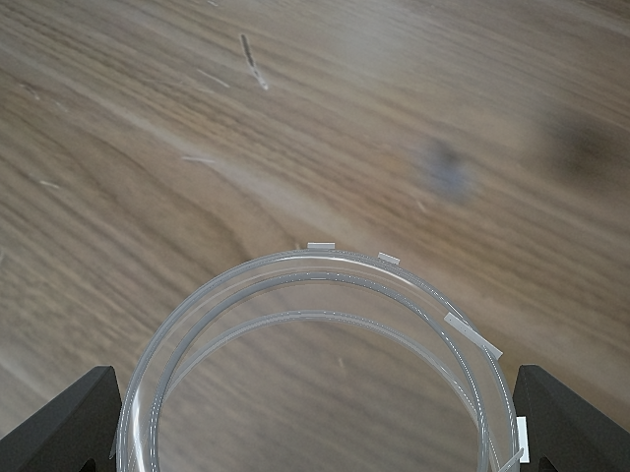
### does pixel (480, 208) sit closer to the lens than pixel (103, 395) does
Answer yes or no.
no

### Which one is closer to the lens, pixel (530, 180) or pixel (557, 422), in this image?
pixel (557, 422)

### Please report the distance between the lens and pixel (533, 433). A rough figure will do. Write numbers in words.
four inches

### Depth estimate for pixel (522, 245), please. A rough figure will do. Write numbers in words.
ten inches

### distance from camera to pixel (187, 88)? A rough figure will do. Write numbers in words.
eleven inches

### How distant is pixel (533, 433) from pixel (522, 245)? A rough figure will do. Write numbers in words.
six inches

